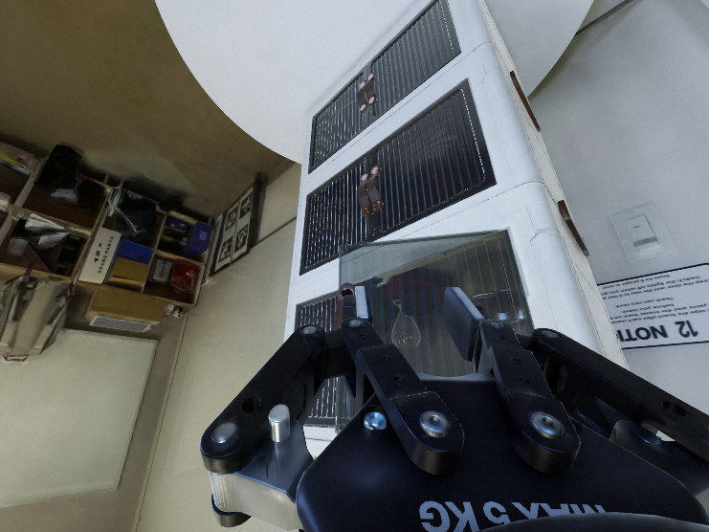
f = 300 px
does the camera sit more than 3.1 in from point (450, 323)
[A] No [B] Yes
B
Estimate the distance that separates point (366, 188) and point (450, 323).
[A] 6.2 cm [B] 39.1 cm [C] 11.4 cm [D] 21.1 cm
B
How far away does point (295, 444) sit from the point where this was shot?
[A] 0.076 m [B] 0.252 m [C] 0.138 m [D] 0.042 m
A
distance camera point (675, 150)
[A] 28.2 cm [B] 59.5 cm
B
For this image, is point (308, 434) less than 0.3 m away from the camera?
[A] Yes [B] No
B
